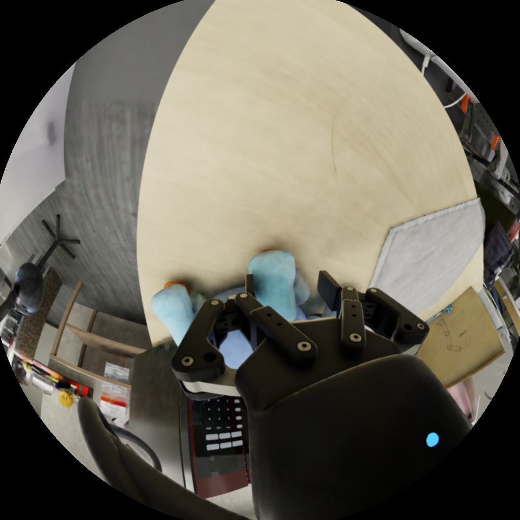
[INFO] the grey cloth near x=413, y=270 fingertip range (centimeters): 24.3
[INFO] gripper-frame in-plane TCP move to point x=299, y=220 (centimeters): 1.2 to the right, 5.4 up
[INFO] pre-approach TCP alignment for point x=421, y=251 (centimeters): 21.8 to the right, 1.8 up
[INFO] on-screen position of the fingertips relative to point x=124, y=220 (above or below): below
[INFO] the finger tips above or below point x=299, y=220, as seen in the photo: below
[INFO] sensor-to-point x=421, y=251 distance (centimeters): 20.4
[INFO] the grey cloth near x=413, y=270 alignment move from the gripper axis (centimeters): 23.8 to the right, 2.4 down
